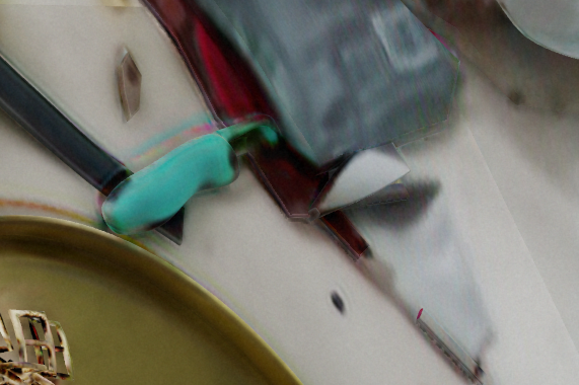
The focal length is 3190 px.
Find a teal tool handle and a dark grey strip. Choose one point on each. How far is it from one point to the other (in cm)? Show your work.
Teal tool handle: at (161, 188), depth ≈ 144.6 cm
Dark grey strip: at (77, 158), depth ≈ 142.6 cm
Offset across the image ≈ 3.9 cm
Depth offset = 144.6 − 142.6 = 2.0 cm
Total distance = √(offset across the image² + depth offset²) = √(3.9² + 2.0²) = 4.4 cm
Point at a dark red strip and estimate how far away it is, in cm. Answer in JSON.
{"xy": [234, 94], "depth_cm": 154.7}
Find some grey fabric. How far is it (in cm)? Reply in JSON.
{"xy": [313, 17], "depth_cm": 161.4}
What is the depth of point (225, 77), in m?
1.55
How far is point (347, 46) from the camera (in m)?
1.63
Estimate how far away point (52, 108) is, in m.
1.43
